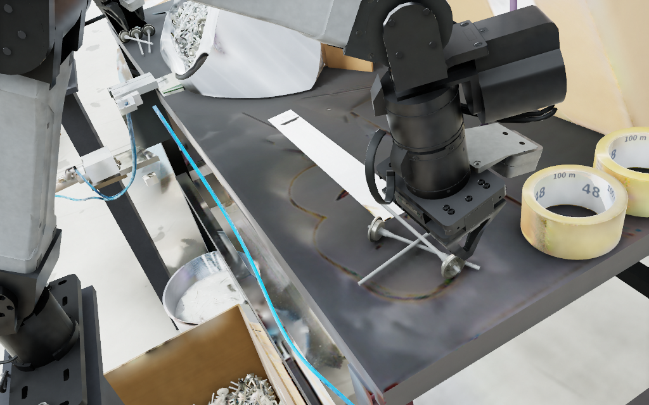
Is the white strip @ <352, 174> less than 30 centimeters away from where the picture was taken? No
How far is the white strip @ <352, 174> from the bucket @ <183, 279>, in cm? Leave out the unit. 100.0
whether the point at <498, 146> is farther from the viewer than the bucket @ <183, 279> No
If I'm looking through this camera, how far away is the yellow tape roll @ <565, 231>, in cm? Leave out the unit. 55.7
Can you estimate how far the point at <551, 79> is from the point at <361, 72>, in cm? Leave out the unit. 65.7
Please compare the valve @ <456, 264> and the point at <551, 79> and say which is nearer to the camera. point at <551, 79>
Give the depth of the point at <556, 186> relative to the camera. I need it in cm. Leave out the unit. 62.7
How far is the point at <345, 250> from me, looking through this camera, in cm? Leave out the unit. 65.2
